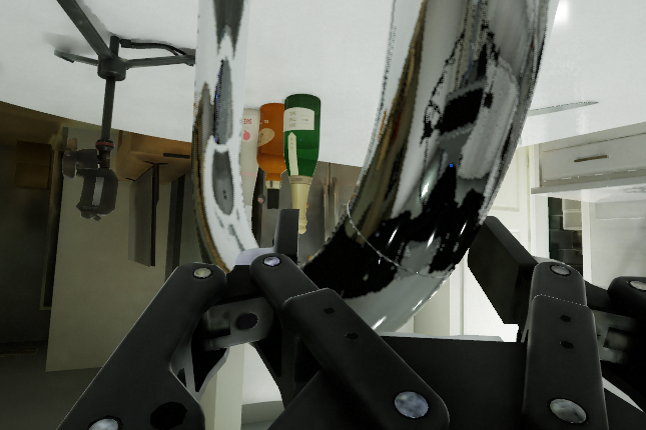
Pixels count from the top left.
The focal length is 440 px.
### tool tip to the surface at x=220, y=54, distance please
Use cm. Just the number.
17.3

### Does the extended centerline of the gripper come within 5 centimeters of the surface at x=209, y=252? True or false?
False

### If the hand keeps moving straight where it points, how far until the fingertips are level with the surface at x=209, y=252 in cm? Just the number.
5.9

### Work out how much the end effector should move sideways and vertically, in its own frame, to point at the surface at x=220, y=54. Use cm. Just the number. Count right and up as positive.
(-8.4, 5.4)

